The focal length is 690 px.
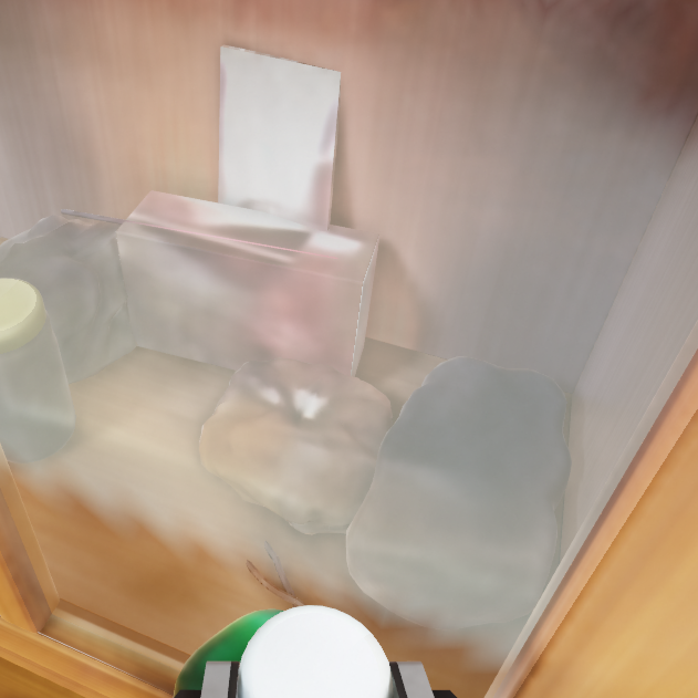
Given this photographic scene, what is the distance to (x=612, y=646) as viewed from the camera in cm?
17.4

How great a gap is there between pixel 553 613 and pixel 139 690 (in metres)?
0.222

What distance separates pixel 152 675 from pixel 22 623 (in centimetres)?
6.5

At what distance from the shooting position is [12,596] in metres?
0.296

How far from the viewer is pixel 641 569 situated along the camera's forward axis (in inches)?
5.98

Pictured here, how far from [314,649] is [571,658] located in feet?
0.244

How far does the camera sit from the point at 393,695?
0.142 meters

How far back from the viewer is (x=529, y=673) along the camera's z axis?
0.196 m

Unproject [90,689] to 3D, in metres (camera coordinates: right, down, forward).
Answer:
(-0.135, 0.174, 0.356)

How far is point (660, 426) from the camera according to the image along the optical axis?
135 mm

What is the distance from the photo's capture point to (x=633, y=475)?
144 millimetres

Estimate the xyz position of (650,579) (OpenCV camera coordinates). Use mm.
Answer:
(61, 46, 153)

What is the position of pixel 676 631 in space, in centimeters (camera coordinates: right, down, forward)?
(6.9, 6.0, 16.2)

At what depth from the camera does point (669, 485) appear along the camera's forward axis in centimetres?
13.4

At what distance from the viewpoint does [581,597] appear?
16.6cm
